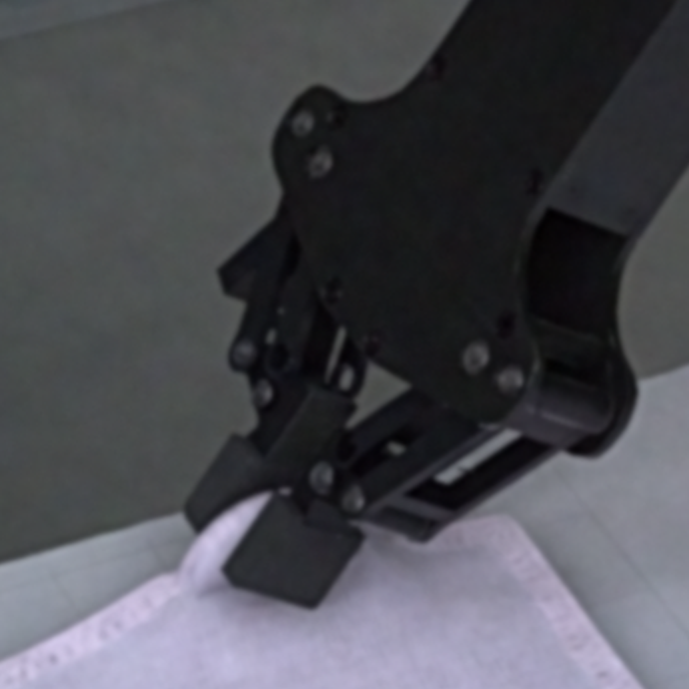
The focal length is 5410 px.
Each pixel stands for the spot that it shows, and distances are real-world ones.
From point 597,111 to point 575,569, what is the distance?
0.12 meters

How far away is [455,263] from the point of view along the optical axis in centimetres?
92.1

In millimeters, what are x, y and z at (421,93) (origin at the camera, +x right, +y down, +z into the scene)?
(13, -44, 938)

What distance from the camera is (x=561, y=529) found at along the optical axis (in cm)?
100.0

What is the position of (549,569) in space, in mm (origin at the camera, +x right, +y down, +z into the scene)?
(37, 41, 981)

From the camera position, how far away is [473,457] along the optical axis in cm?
101.5

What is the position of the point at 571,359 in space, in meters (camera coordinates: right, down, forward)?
(0.039, 0.003, 0.916)

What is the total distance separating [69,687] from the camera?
948 mm

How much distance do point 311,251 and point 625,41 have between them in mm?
78

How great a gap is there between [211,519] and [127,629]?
24mm

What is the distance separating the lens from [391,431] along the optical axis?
3.042ft

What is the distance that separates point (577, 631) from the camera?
96.9 cm

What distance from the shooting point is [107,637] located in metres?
0.95

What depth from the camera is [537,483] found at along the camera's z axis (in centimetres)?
101.0

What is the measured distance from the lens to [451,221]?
92.4 centimetres
